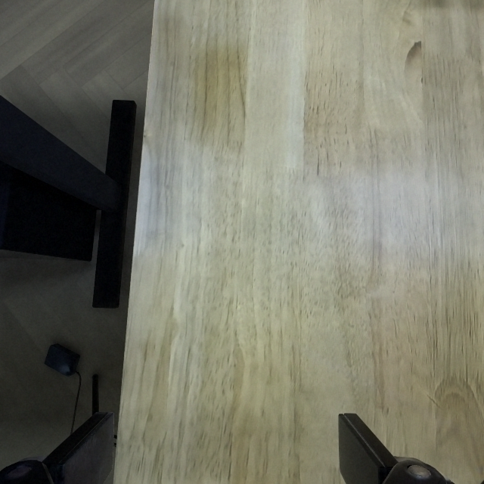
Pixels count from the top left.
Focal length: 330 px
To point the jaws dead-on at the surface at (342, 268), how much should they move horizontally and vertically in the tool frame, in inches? Shift 3.4 inches to the right and 2.7 inches up.
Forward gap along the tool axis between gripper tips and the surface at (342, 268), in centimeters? Roughly 11.7 centimeters.
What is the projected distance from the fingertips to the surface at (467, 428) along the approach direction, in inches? 4.4 inches from the fingertips.
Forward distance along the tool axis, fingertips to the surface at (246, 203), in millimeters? The surface at (246, 203) is 120 millimeters ahead.
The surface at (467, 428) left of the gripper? nope
